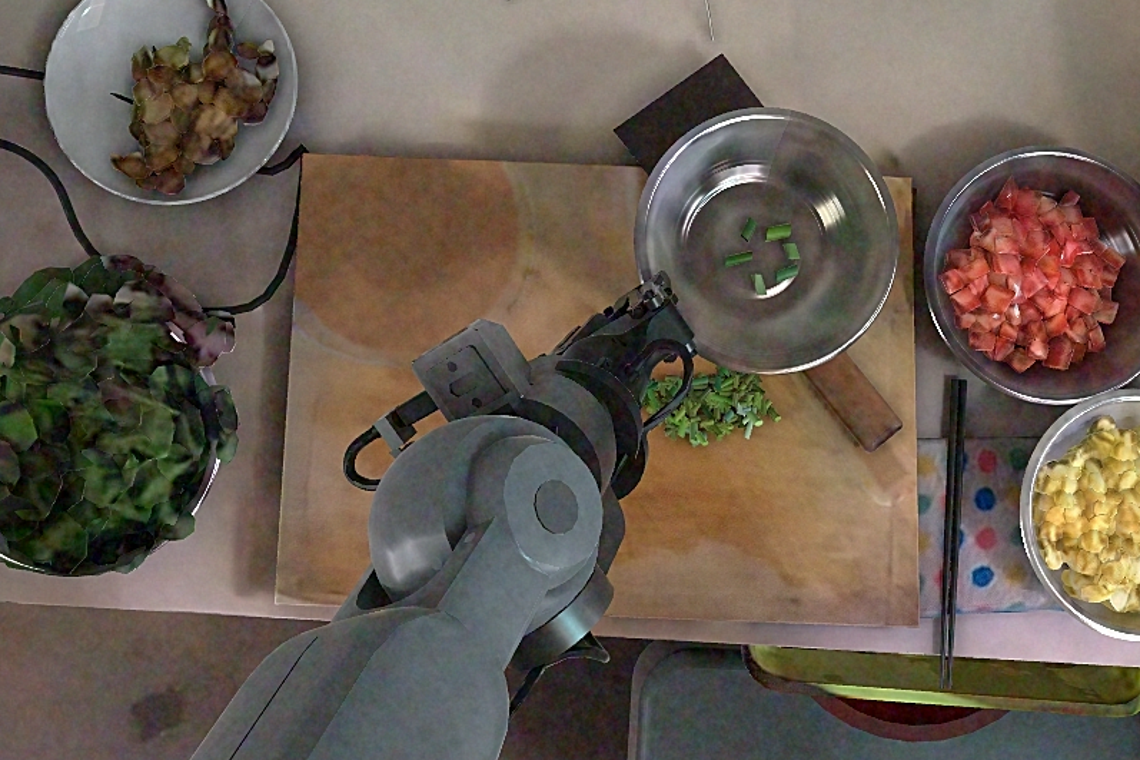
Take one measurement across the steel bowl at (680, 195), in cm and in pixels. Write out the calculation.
Actual size ≈ 16.6 cm
Edges: (687, 133), (852, 344)
Size in pixels = √((852 − 687)² + (344 − 133)²) = 268 px
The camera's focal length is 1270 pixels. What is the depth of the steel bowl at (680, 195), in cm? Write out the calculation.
Distance from the camera = focal length × actual size ÷ size in pixels = 1270 × 16.6 ÷ 268 = 78.7 cm
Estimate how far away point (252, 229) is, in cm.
91.0
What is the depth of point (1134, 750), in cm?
139.0
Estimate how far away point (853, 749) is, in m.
1.369
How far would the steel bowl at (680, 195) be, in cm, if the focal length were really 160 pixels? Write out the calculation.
Distance from the camera = focal length × actual size ÷ size in pixels = 160 × 16.6 ÷ 268 = 9.9 cm
